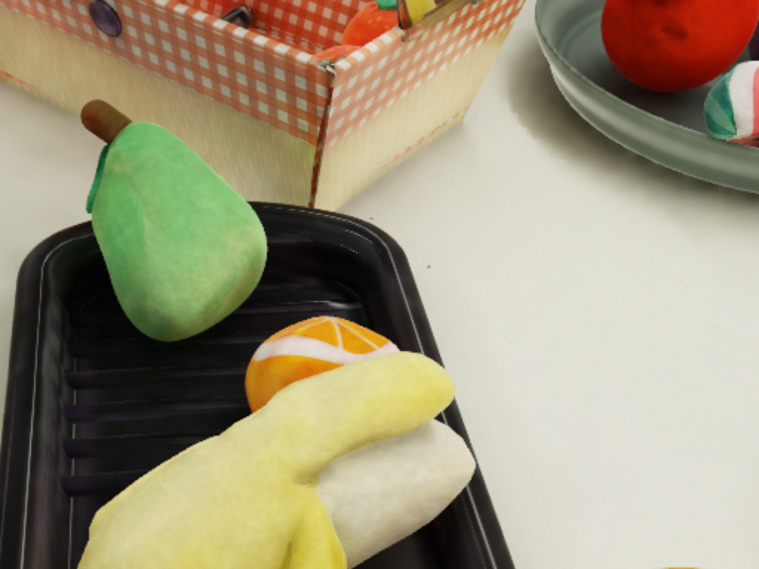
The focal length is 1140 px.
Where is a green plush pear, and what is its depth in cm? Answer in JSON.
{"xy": [151, 178], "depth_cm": 41.1}
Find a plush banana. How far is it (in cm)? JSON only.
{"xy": [273, 566], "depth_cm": 31.9}
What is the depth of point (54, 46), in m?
0.558
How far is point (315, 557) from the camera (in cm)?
31.2
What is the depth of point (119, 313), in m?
0.460
